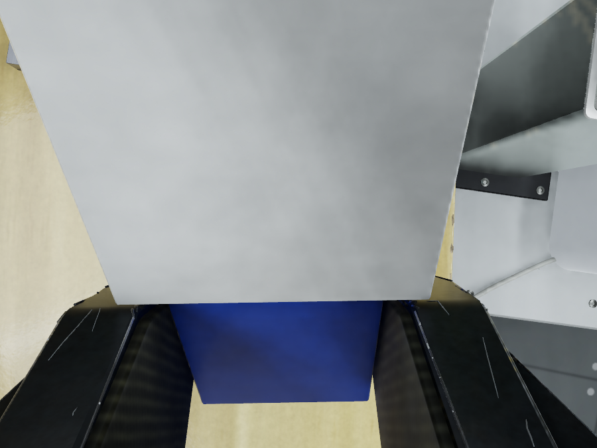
Seen from the camera, the surface at (135,101) lies at a depth of 4.1 centimeters.
The depth at the surface at (122,54) is 3.8 centimeters.
Of the surface at (543,263) and the surface at (108,385), the lower depth value goes to the surface at (108,385).
Checking the surface at (547,259) against the surface at (106,356), the farther from the camera turns out to be the surface at (547,259).
The surface at (135,101) and the surface at (106,356) sit about 2.3 centimeters from each other.
Between the surface at (108,385) and the surface at (547,259), the distance is 84.7 centimeters.
